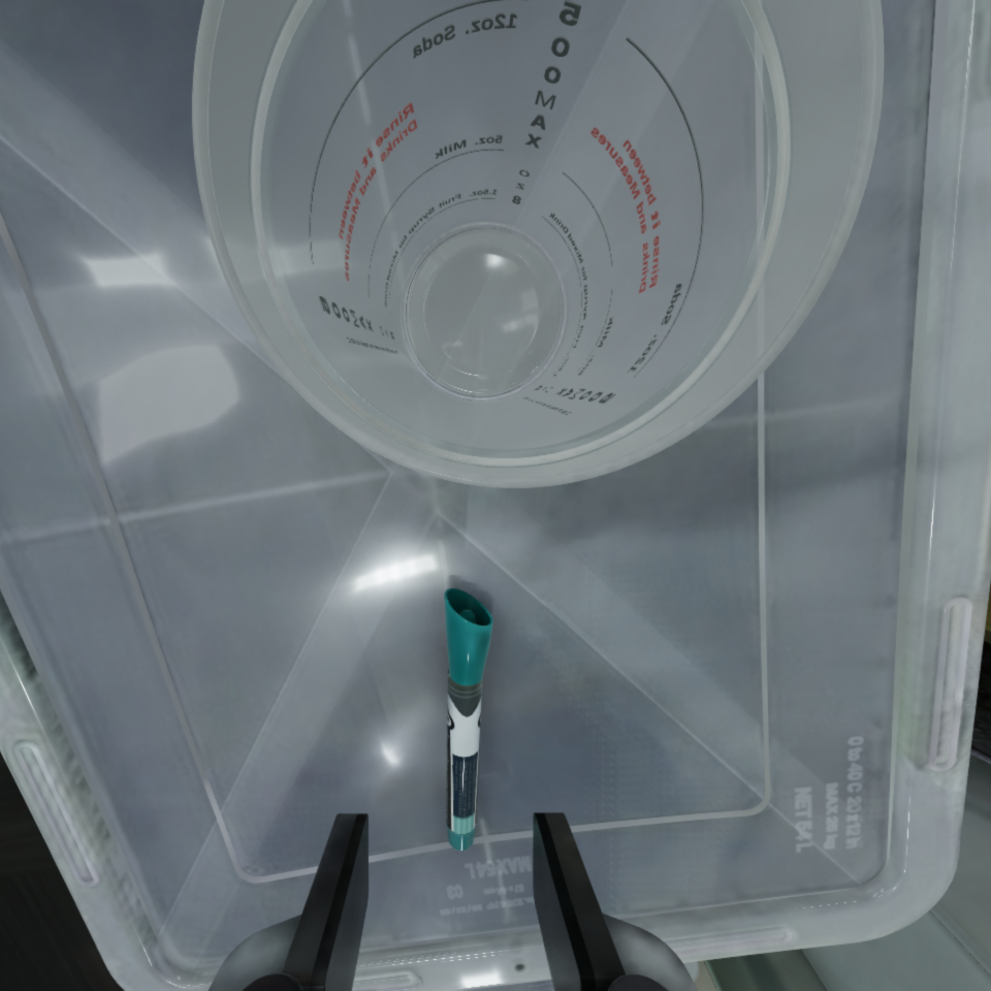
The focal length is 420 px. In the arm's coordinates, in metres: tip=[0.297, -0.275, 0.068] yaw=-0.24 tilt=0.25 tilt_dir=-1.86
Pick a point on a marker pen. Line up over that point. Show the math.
Marker pen: at (459, 837)
Where the gripper would land: (451, 656)
Error right in the picture: about 0.005 m
Error up in the picture: about -0.100 m
Picture right, in the arm's axes = (cos(yaw), sin(yaw)) = (cos(-0.24), sin(-0.24)) = (0.971, -0.238)
Picture up, in the arm's axes = (-sin(yaw), cos(yaw)) = (0.238, 0.971)
Move = error right * picture right + error up * picture up = 0.005 * (0.971, -0.238) + (-0.100) * (0.238, 0.971) = (-0.019, -0.098) m
Target = tip + move = (0.297, -0.275) + (-0.019, -0.098) = (0.278, -0.373) m
Length of the move = sqrt((-0.019)^2 + (-0.098)^2) = 0.100 m
Lined up before the move (within 0.02 m)? 0.100 >= 0.02, so no
